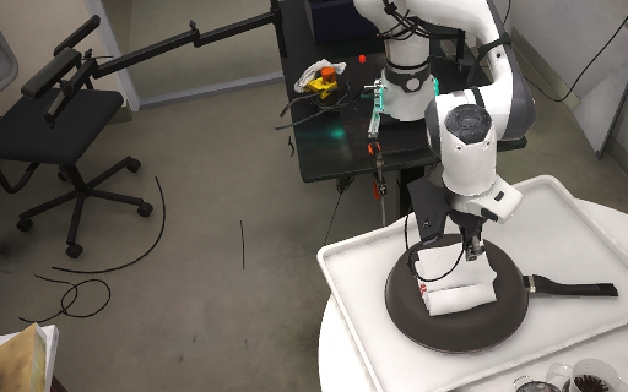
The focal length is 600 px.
Q1. What's the z-distance of pixel <223, 152> from the camera (centimeters)? Just the number.
A1. 297

Q2. What's the z-distance of pixel <99, 341> from the camera (centimeters)? Just the number.
A2. 224

Q3. What's the z-distance of the clear plastic measuring jug near <555, 370> from the camera (centimeters)? Just the number.
A3. 113

Q4. What's the z-distance of the emergency stop box near <328, 80> from the camera (centimeters)? Just the number.
A4. 172

Q5. What's the z-distance of the office chair near <27, 145> from the camera (centimeters)? Just the number.
A5. 232

Q6. What's the z-distance of the frying pan near <490, 332> from the camera (centimeters)? Just the number.
A6. 121

